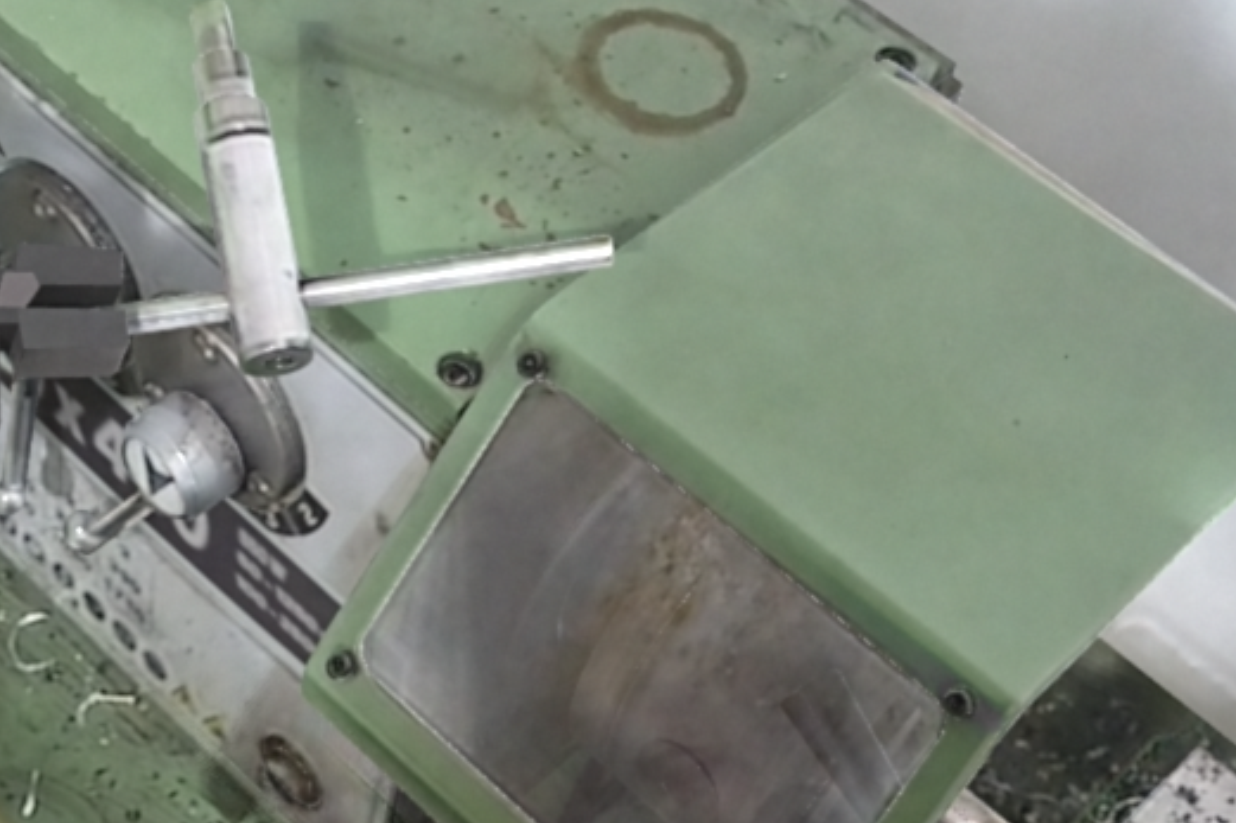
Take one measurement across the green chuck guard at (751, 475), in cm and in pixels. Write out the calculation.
True size ~ 12.9 cm
Opposite edges: (555, 295), (1016, 718)
Size in pixels = sqrt((1016 - 555)**2 + (718 - 295)**2) = 626 px
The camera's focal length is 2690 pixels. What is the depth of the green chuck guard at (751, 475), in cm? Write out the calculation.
Depth = focal length * true size / size in pixels = 2690 * 12.9 / 626 = 55.4 cm
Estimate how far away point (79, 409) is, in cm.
72.5
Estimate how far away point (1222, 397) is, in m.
0.570
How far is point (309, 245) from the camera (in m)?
0.610
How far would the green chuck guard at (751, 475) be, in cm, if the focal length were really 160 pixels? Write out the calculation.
Depth = focal length * true size / size in pixels = 160 * 12.9 / 626 = 3.3 cm
